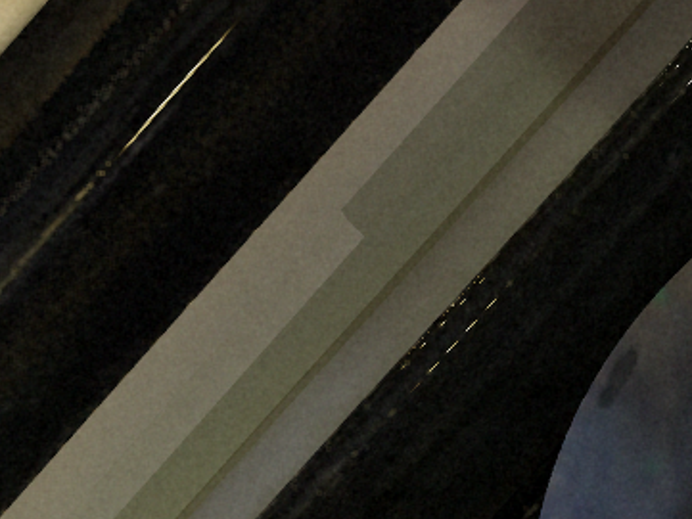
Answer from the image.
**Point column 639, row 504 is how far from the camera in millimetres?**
140 millimeters

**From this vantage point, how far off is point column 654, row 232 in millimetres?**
481 millimeters

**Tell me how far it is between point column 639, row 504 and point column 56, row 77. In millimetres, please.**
167 millimeters

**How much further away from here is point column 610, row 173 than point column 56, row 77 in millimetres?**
161 millimeters

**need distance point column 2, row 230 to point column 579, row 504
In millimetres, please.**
146 millimeters

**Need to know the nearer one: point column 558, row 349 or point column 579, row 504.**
point column 579, row 504

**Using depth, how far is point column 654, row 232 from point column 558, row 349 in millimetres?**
64 millimeters

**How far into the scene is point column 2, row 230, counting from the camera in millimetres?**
251 millimeters

